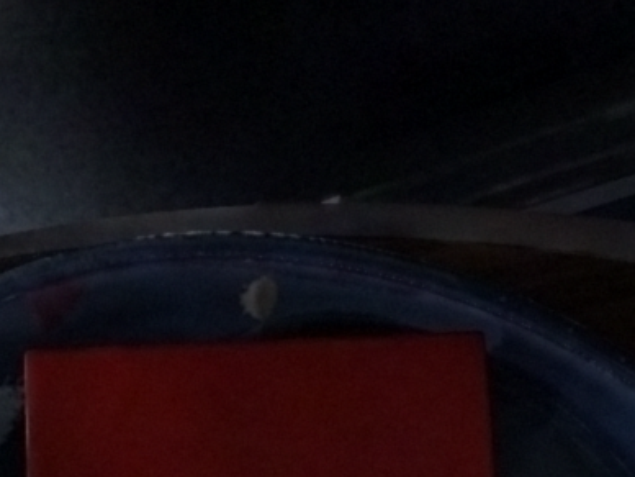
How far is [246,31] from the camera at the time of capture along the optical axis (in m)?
1.349

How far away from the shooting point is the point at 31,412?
0.625 feet

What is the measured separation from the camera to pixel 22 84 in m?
1.413

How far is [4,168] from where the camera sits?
56.69 inches

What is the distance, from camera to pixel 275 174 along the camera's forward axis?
4.519 ft

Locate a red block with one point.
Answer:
[131, 471]

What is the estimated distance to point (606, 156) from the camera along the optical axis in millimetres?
779

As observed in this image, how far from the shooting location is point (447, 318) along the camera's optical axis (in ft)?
0.710

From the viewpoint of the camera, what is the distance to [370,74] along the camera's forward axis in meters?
1.333

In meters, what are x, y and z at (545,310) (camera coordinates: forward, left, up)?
(0.172, -0.027, -0.008)
